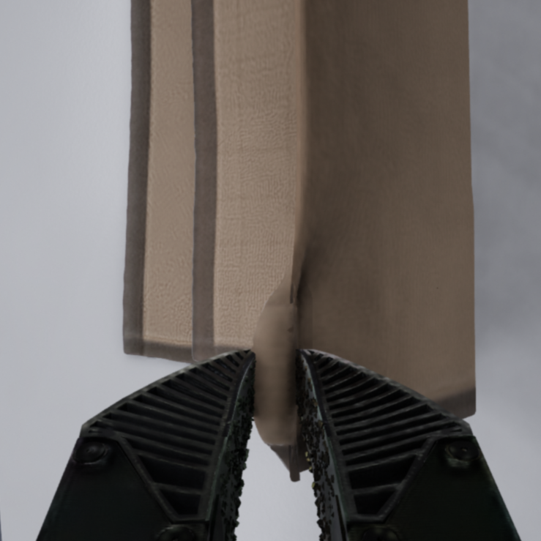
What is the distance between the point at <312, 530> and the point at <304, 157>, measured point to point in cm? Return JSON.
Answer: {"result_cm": 28.1}
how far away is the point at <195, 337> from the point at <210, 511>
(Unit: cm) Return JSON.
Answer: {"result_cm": 32.6}
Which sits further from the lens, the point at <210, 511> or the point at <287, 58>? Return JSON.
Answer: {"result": "point at <287, 58>"}
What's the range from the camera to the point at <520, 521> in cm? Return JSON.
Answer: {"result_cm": 33.4}
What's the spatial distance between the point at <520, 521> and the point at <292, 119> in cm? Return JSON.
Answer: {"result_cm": 24.8}
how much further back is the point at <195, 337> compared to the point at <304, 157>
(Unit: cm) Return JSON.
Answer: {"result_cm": 25.4}
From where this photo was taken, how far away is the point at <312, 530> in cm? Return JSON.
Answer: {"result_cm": 38.9}
